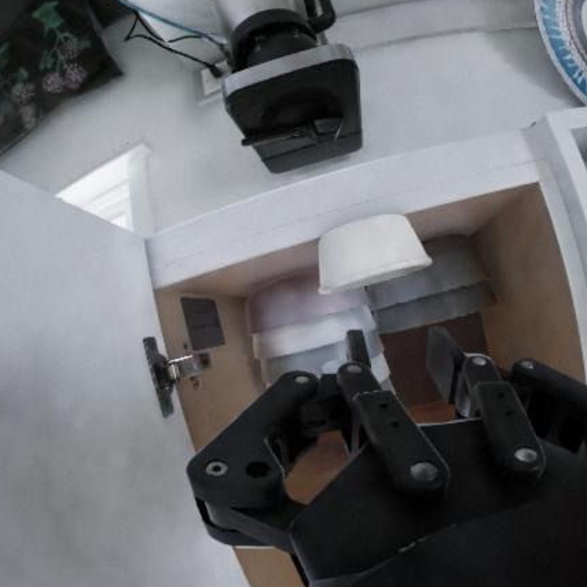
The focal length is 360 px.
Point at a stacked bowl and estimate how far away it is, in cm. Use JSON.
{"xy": [279, 340], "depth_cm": 42.0}
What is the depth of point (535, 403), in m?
0.12
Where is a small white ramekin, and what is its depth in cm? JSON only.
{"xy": [378, 237], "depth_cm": 24.8}
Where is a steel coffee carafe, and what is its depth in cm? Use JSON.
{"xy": [246, 11], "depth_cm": 40.7}
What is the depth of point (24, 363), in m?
0.13
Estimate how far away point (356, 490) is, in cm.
7.3
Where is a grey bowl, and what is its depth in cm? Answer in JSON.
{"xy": [461, 298], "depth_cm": 39.9}
